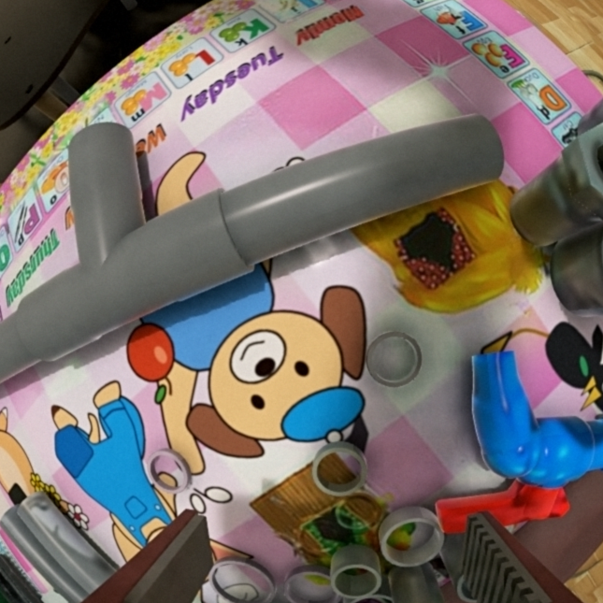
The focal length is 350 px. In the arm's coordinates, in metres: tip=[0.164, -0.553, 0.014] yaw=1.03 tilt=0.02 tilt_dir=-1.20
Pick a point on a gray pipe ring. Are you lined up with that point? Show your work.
Gray pipe ring: pixel (332, 447)
Where the gripper would land: (340, 460)
Offset right in the image ~ -0.003 m
Offset up in the image ~ 0.010 m
Image right, in the arm's axes = (cos(yaw), sin(yaw)) = (cos(1.03), sin(1.03)) = (0.515, 0.857)
Image up, in the arm's axes = (-sin(yaw), cos(yaw)) = (-0.857, 0.515)
Move = offset right * image right + offset up * image up = -0.003 * (0.515, 0.857) + 0.010 * (-0.857, 0.515) = (-0.010, 0.003) m
Target = tip + move = (0.164, -0.553) + (-0.010, 0.003) = (0.154, -0.550) m
Length of the move = sqrt((-0.010)**2 + 0.003**2) = 0.010 m
Lined up (within 0.02 m)? 0.010 < 0.02, so yes
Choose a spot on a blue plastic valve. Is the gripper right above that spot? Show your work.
Blue plastic valve: pixel (499, 411)
Where the gripper would land: (340, 460)
Offset right in the image ~ 0.063 m
Offset up in the image ~ 0.027 m
Image right, in the arm's axes = (cos(yaw), sin(yaw)) = (cos(1.03), sin(1.03)) = (0.515, 0.857)
Image up, in the arm's axes = (-sin(yaw), cos(yaw)) = (-0.857, 0.515)
Move = offset right * image right + offset up * image up = 0.063 * (0.515, 0.857) + 0.027 * (-0.857, 0.515) = (0.009, 0.068) m
Target = tip + move = (0.164, -0.553) + (0.009, 0.068) = (0.173, -0.485) m
Length of the move = sqrt(0.009**2 + 0.068**2) = 0.069 m
Lined up (within 0.02 m)? 0.069 >= 0.02, so no
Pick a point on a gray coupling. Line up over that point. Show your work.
Gray coupling: pixel (575, 181)
Where the gripper would land: (340, 460)
Offset right in the image ~ 0.084 m
Offset up in the image ~ 0.111 m
Image right, in the arm's axes = (cos(yaw), sin(yaw)) = (cos(1.03), sin(1.03)) = (0.515, 0.857)
Image up, in the arm's axes = (-sin(yaw), cos(yaw)) = (-0.857, 0.515)
Move = offset right * image right + offset up * image up = 0.084 * (0.515, 0.857) + 0.111 * (-0.857, 0.515) = (-0.052, 0.129) m
Target = tip + move = (0.164, -0.553) + (-0.052, 0.129) = (0.112, -0.424) m
Length of the move = sqrt((-0.052)**2 + 0.129**2) = 0.139 m
Lined up already (within 0.02 m)? 0.139 >= 0.02, so no
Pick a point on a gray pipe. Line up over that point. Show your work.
Gray pipe: pixel (410, 164)
Where the gripper would land: (340, 460)
Offset right in the image ~ 0.027 m
Offset up in the image ~ 0.122 m
Image right, in the arm's axes = (cos(yaw), sin(yaw)) = (cos(1.03), sin(1.03)) = (0.515, 0.857)
Image up, in the arm's axes = (-sin(yaw), cos(yaw)) = (-0.857, 0.515)
Move = offset right * image right + offset up * image up = 0.027 * (0.515, 0.857) + 0.122 * (-0.857, 0.515) = (-0.091, 0.086) m
Target = tip + move = (0.164, -0.553) + (-0.091, 0.086) = (0.073, -0.467) m
Length of the move = sqrt((-0.091)**2 + 0.086**2) = 0.125 m
Lined up already (within 0.02 m)? 0.125 >= 0.02, so no
